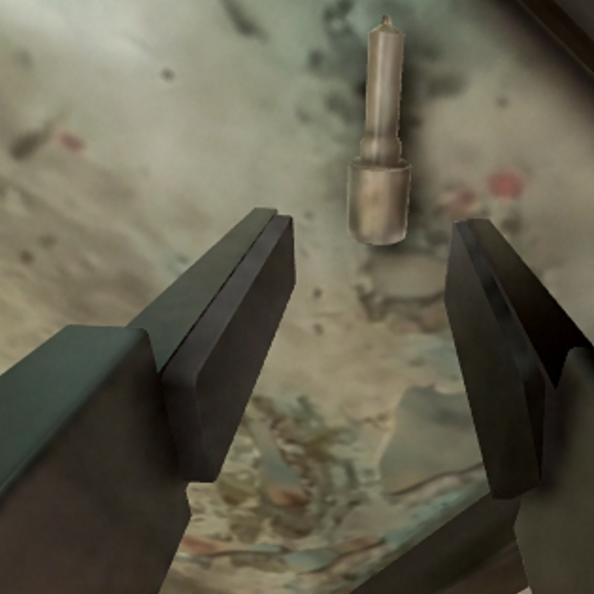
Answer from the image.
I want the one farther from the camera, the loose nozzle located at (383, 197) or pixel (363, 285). pixel (363, 285)
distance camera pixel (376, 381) approx. 128 mm
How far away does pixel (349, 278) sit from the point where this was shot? approx. 110 mm
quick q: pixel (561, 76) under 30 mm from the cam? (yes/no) no
